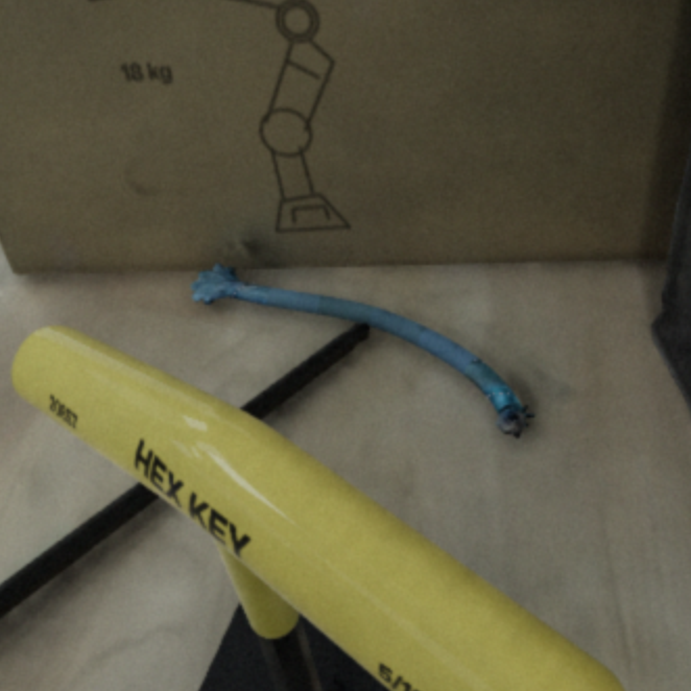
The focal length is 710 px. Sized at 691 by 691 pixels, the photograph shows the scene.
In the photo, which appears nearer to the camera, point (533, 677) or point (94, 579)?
point (533, 677)

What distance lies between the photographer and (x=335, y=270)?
479 mm

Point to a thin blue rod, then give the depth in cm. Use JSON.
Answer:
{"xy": [207, 284], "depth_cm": 45.8}

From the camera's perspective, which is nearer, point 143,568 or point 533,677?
point 533,677

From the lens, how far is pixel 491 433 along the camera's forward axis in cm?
35.9

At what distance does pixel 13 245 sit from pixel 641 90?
421 millimetres

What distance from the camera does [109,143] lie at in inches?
16.96

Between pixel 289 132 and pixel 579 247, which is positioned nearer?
pixel 289 132

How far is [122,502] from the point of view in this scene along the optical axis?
33.3cm

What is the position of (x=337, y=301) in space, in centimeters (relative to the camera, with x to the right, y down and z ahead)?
(-0.6, -2.9, 43.2)

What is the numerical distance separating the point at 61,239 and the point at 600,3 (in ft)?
1.218

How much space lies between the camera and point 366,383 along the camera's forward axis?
15.53 inches

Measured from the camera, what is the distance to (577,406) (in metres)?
0.366

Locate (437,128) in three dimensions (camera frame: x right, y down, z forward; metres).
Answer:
(0.053, -0.127, 0.400)

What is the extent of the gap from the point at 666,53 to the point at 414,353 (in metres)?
0.208

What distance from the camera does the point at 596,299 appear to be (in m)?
0.426

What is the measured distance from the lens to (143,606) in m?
0.310

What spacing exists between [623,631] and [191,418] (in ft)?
0.757
